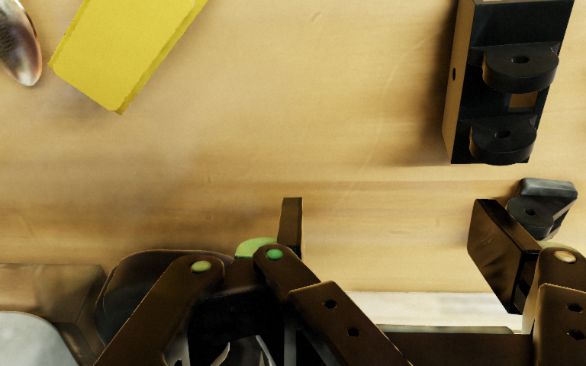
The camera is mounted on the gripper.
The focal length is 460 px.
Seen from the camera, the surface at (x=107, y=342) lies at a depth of 31.7 cm.
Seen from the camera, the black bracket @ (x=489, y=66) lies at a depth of 17.1 cm.
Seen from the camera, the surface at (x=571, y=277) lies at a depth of 11.0 cm.
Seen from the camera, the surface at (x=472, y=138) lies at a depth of 19.5 cm.
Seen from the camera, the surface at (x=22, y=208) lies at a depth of 30.8 cm.
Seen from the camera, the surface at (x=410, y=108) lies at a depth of 24.0 cm.
